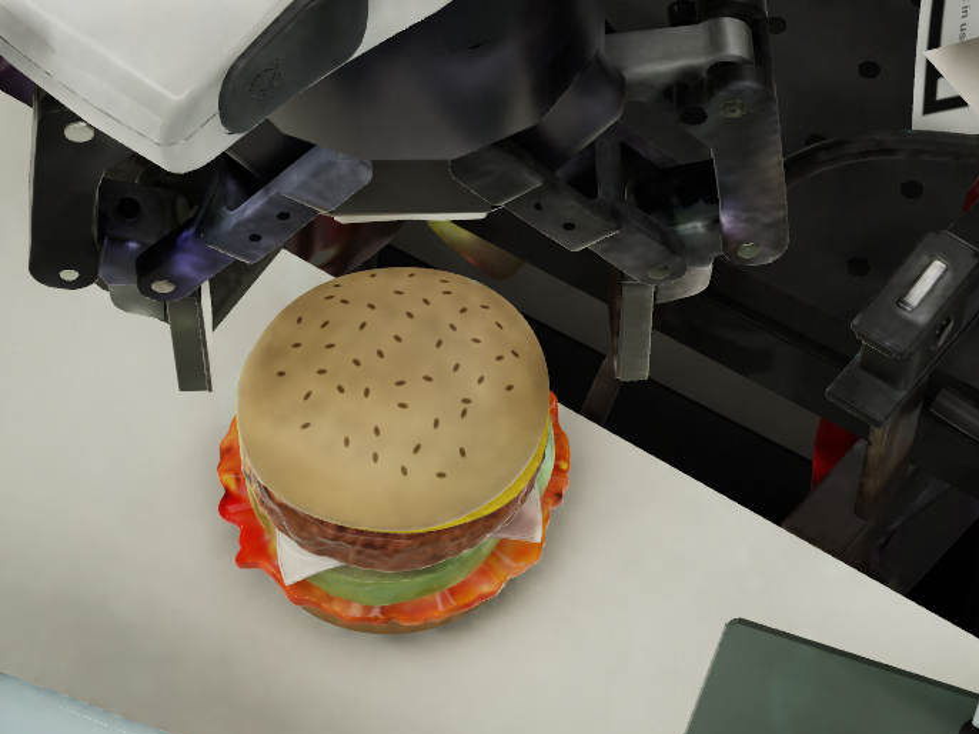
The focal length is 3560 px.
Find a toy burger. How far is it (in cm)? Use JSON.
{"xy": [444, 490], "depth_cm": 75.9}
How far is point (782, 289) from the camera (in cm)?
83.5
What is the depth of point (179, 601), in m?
0.803
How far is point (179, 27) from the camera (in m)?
0.561
